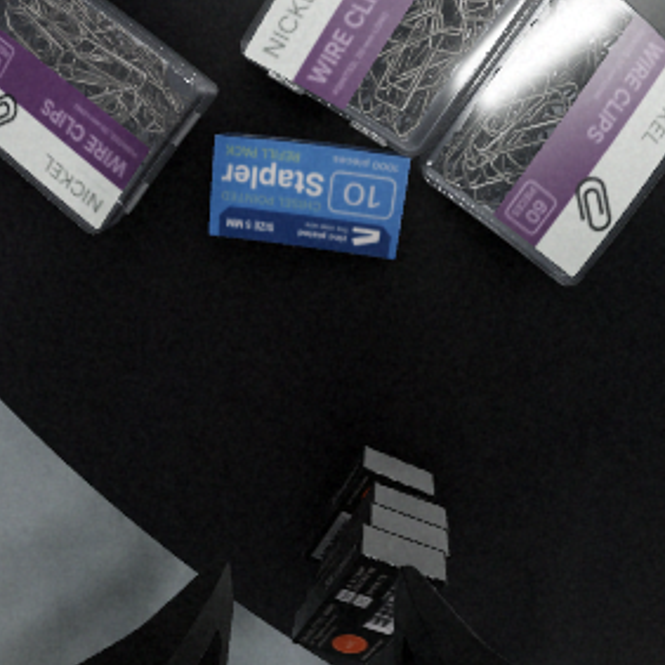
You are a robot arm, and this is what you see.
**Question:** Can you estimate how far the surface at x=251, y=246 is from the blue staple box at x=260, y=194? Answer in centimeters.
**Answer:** ~2.3 centimeters

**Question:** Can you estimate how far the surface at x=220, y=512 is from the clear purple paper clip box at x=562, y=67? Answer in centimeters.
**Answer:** ~18.9 centimeters

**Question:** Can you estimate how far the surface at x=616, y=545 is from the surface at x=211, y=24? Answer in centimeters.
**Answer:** ~24.1 centimeters

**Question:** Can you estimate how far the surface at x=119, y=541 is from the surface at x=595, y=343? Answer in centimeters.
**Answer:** ~20.2 centimeters

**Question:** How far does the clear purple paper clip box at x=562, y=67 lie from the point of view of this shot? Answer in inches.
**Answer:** Around 4.2 inches.

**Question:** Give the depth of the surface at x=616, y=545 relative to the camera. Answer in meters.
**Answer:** The depth is 0.195 meters.

